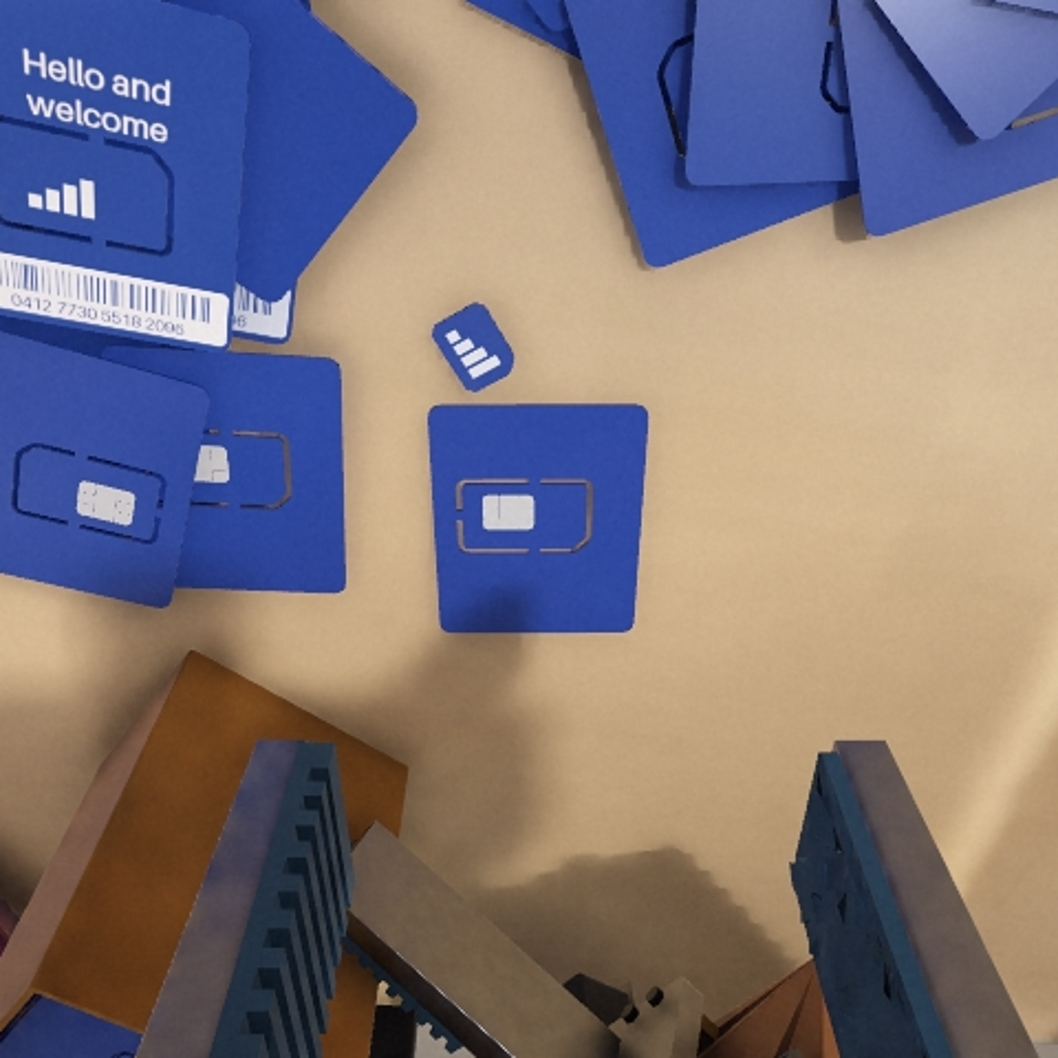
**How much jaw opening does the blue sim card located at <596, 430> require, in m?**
0.043m.

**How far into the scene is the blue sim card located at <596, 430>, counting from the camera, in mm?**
188mm.

